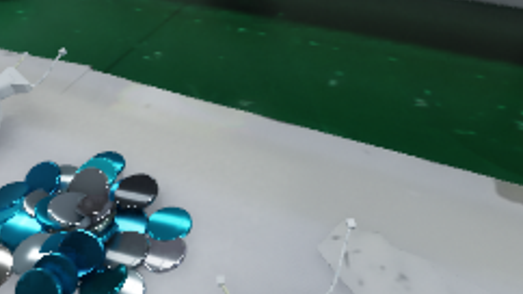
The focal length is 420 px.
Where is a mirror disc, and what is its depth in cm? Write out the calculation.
Pixel: (161, 219)
Edge pixels: (147, 224), (191, 224)
Apparent size = 191 - 147 = 44 px
Real size ≈ 2.7 cm
Depth = focal length * real size / apparent size = 420 * 2.7 / 44 = 25.8 cm
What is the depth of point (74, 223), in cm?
25.4
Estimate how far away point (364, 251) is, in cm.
24.0
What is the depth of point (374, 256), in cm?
23.8
